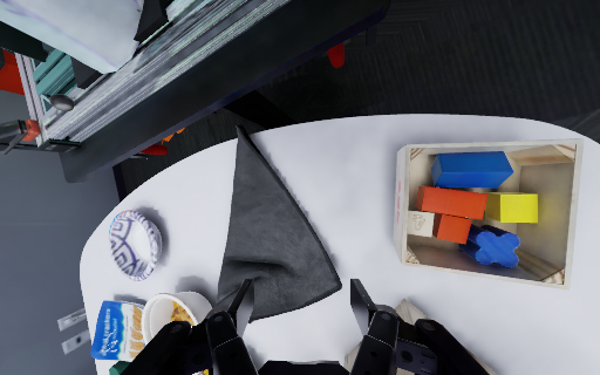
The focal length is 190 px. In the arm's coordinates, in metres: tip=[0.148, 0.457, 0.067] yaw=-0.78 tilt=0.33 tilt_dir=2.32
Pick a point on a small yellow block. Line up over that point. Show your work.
Small yellow block: at (523, 204)
Where the gripper would land: (331, 233)
Offset right in the image ≈ 0.201 m
Offset up in the image ≈ 0.058 m
Image right, in the arm's axes = (cos(yaw), sin(yaw)) = (cos(-0.78), sin(-0.78)) = (0.711, -0.703)
Image up, in the arm's axes = (-sin(yaw), cos(yaw)) = (0.703, 0.711)
Move = offset right × image right + offset up × image up = 0.201 × (0.711, -0.703) + 0.058 × (0.703, 0.711) = (0.184, -0.100) m
New position = tip + move = (0.148, 0.457) + (0.184, -0.100) = (0.332, 0.357) m
Distance to move = √(0.184² + (-0.100)²) = 0.209 m
Already lined up (within 0.02 m)? 0.209 ≥ 0.02, so no
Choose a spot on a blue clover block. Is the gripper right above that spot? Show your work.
Blue clover block: at (498, 246)
Where the gripper would land: (331, 233)
Offset right in the image ≈ 0.179 m
Offset up in the image ≈ 0.015 m (measured in the arm's xy plane; from this camera angle, the point appears below the landing spot)
Image right, in the arm's axes = (cos(yaw), sin(yaw)) = (cos(-0.78), sin(-0.78)) = (0.711, -0.703)
Image up, in the arm's axes = (-sin(yaw), cos(yaw)) = (0.703, 0.711)
Move = offset right × image right + offset up × image up = 0.179 × (0.711, -0.703) + 0.015 × (0.703, 0.711) = (0.138, -0.115) m
New position = tip + move = (0.148, 0.457) + (0.138, -0.115) = (0.286, 0.342) m
Distance to move = √(0.138² + (-0.115)²) = 0.180 m
Lined up (within 0.02 m)? 0.180 ≥ 0.02, so no
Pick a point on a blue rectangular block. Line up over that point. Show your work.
Blue rectangular block: at (481, 164)
Where the gripper would land: (331, 233)
Offset right in the image ≈ 0.163 m
Offset up in the image ≈ 0.100 m
Image right, in the arm's axes = (cos(yaw), sin(yaw)) = (cos(-0.78), sin(-0.78)) = (0.711, -0.703)
Image up, in the arm's axes = (-sin(yaw), cos(yaw)) = (0.703, 0.711)
Move = offset right × image right + offset up × image up = 0.163 × (0.711, -0.703) + 0.100 × (0.703, 0.711) = (0.186, -0.043) m
New position = tip + move = (0.148, 0.457) + (0.186, -0.043) = (0.334, 0.414) m
Distance to move = √(0.186² + (-0.043)²) = 0.191 m
Already lined up (within 0.02 m)? 0.191 ≥ 0.02, so no
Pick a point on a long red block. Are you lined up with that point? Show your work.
Long red block: at (444, 199)
Where the gripper would land: (331, 233)
Offset right in the image ≈ 0.135 m
Offset up in the image ≈ 0.061 m
Image right, in the arm's axes = (cos(yaw), sin(yaw)) = (cos(-0.78), sin(-0.78)) = (0.711, -0.703)
Image up, in the arm's axes = (-sin(yaw), cos(yaw)) = (0.703, 0.711)
Move = offset right × image right + offset up × image up = 0.135 × (0.711, -0.703) + 0.061 × (0.703, 0.711) = (0.139, -0.052) m
New position = tip + move = (0.148, 0.457) + (0.139, -0.052) = (0.287, 0.405) m
Distance to move = √(0.139² + (-0.052)²) = 0.148 m
Lined up (within 0.02 m)? 0.148 ≥ 0.02, so no
